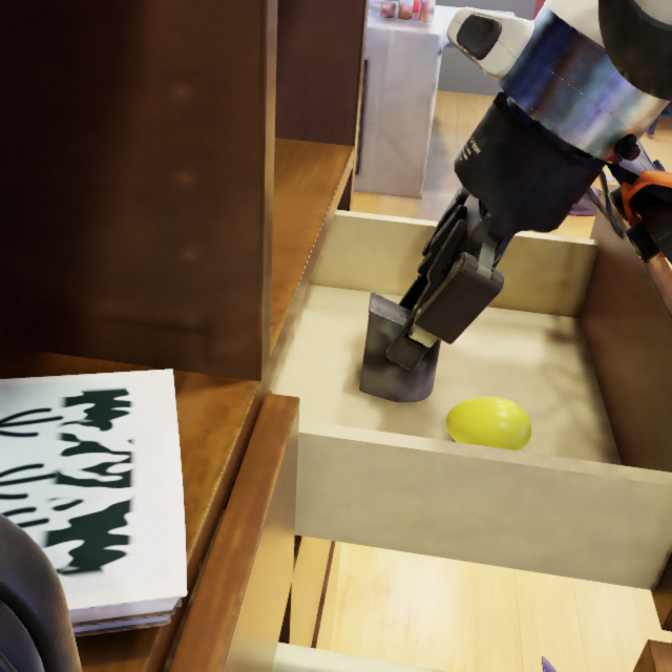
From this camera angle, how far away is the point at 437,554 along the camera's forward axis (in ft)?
1.336

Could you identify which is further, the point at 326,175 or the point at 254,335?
the point at 326,175

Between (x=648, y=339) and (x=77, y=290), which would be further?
(x=648, y=339)

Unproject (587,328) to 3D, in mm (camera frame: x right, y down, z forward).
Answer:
(209, -7, 607)

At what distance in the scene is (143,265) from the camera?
0.297m

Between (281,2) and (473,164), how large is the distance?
9.57 inches

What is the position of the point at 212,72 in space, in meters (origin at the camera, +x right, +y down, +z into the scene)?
(-0.043, -0.091, 0.254)

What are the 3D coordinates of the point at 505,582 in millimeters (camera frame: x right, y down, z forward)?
(372, 540, 1600)

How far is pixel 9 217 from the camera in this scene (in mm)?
295

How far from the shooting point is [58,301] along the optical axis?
0.313m

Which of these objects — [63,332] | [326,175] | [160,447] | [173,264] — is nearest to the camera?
[160,447]

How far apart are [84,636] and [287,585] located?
17.3 cm

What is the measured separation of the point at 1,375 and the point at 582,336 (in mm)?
463

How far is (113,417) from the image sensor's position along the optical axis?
0.260 metres

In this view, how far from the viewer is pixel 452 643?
4.797ft

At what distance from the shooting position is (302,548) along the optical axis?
0.439 metres

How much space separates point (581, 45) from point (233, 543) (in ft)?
0.963

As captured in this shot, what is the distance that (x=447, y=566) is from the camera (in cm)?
162.7

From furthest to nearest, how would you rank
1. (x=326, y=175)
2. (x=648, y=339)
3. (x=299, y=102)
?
(x=299, y=102) > (x=326, y=175) > (x=648, y=339)

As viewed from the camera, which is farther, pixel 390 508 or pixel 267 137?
pixel 390 508

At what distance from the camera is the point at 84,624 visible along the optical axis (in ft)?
0.648

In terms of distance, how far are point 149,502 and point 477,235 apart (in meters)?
0.269

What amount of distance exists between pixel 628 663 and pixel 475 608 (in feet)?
1.018
